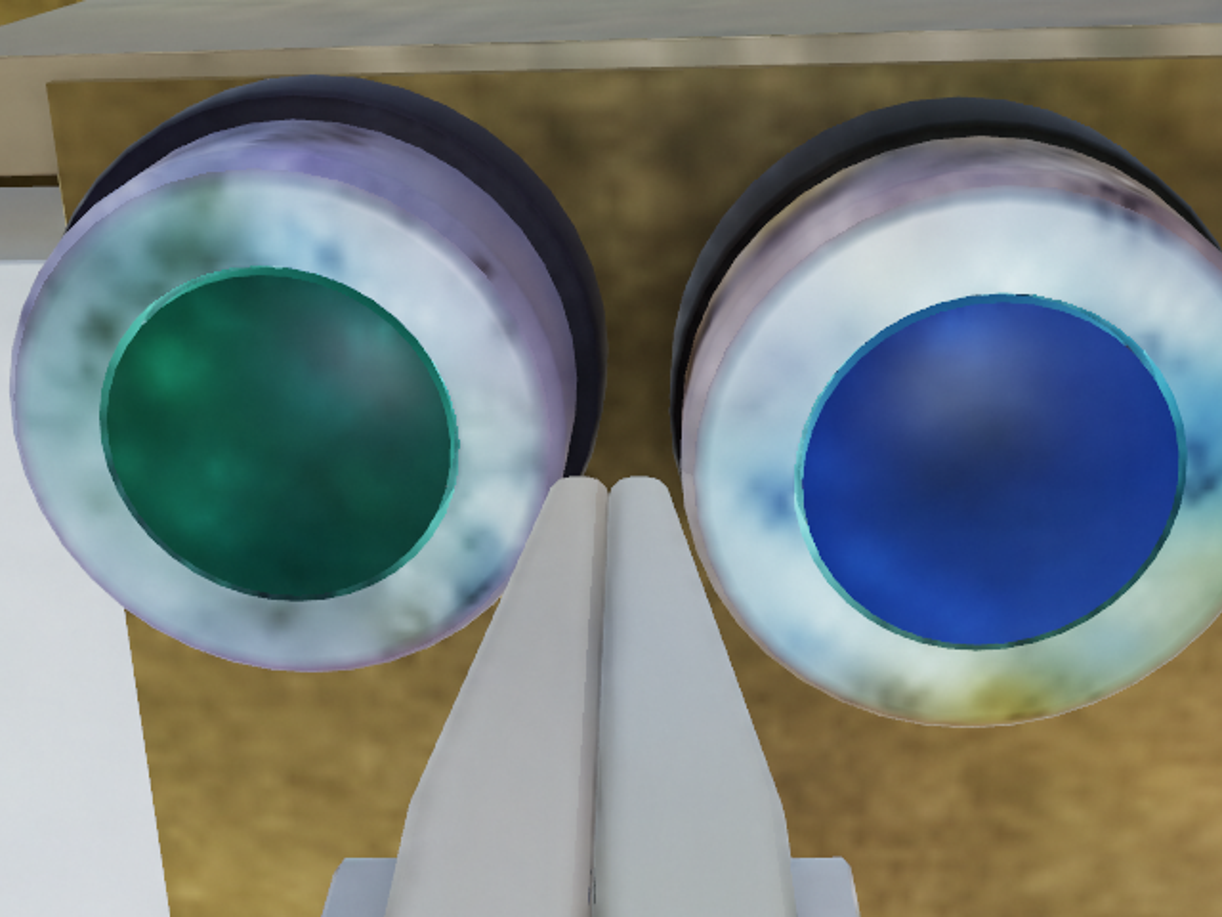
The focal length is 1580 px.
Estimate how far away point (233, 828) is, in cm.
24.8
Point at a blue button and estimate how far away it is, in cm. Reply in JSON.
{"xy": [1056, 446], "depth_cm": 17.4}
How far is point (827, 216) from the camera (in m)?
0.173
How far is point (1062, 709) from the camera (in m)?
0.191
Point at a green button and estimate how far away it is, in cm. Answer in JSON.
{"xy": [296, 430], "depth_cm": 18.1}
